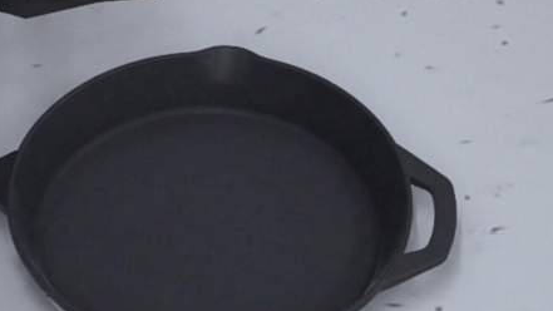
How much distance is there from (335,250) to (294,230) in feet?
0.09

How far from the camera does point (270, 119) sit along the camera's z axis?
91.69 inches

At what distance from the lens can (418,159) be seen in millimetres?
2268

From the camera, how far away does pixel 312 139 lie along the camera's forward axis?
232.0 cm

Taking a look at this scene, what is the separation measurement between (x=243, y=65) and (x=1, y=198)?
17.2 cm

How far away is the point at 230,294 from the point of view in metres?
2.24

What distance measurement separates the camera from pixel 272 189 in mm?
2295

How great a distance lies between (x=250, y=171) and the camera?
90.70 inches

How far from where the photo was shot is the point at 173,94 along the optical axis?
2.33 metres

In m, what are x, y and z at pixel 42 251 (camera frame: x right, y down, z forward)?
(-0.129, 0.053, 2.259)

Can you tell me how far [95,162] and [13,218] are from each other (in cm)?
9.0

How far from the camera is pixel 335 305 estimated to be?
2.24m

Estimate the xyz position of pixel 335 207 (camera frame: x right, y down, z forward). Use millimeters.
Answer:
(33, 29, 2287)

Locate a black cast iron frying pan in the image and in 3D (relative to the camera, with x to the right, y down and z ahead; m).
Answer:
(268,168), at (-0.004, 0.007, 2.305)

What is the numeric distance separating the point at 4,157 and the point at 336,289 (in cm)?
19.7
